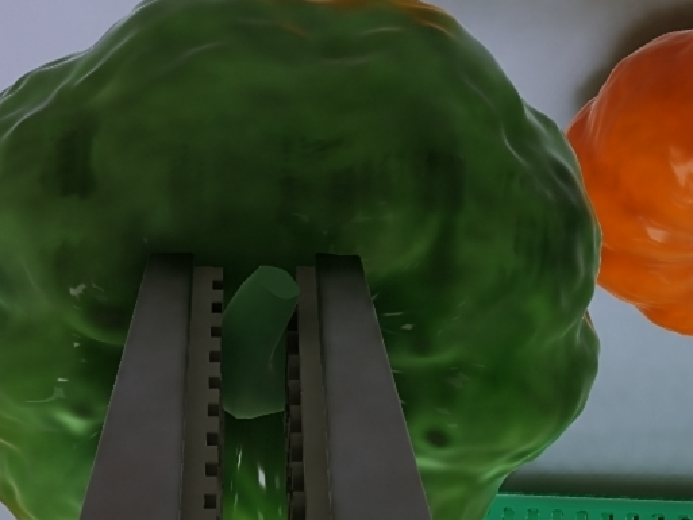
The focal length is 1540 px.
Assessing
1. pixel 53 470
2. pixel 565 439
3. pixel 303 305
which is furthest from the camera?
pixel 565 439

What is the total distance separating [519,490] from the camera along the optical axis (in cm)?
50.0

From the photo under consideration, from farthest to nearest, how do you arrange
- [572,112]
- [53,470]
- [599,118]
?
[572,112] > [599,118] > [53,470]

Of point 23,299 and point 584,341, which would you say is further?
point 584,341

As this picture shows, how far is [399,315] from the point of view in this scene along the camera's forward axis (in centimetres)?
16.7

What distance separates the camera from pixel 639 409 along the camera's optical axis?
0.46 m

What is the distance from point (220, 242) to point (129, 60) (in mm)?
24

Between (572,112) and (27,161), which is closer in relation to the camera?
(27,161)

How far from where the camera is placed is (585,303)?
0.18 metres

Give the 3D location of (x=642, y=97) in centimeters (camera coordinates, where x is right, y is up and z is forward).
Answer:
(6.1, 3.3, 32.0)

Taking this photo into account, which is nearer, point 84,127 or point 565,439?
point 84,127

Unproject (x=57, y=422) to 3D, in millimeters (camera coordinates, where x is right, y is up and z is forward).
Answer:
(-33, -18, 173)

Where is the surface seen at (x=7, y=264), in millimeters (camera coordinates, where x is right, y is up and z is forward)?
(-37, 0, 166)

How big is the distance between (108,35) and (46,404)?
0.140ft

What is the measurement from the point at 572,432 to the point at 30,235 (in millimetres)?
329

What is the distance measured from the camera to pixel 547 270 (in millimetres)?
173

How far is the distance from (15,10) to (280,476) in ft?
0.73

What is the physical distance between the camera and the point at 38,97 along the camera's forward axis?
0.17 metres

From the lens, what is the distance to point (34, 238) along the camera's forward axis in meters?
0.16

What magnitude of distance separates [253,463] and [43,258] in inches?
1.42

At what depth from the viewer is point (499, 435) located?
0.589ft

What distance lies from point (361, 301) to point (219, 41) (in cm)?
3.4

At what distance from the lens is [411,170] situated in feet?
0.53
